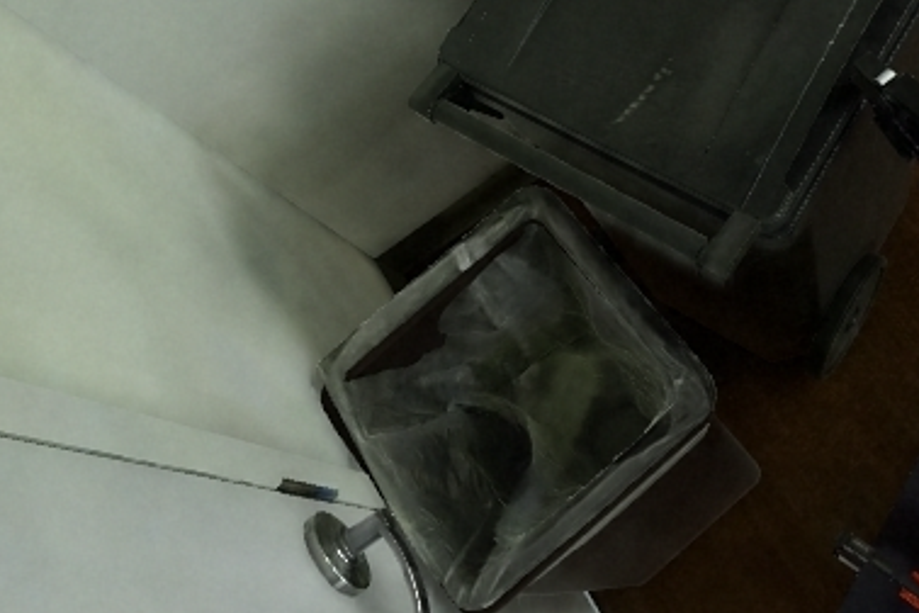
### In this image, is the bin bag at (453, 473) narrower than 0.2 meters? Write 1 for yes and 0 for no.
0

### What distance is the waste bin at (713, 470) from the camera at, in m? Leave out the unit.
1.45

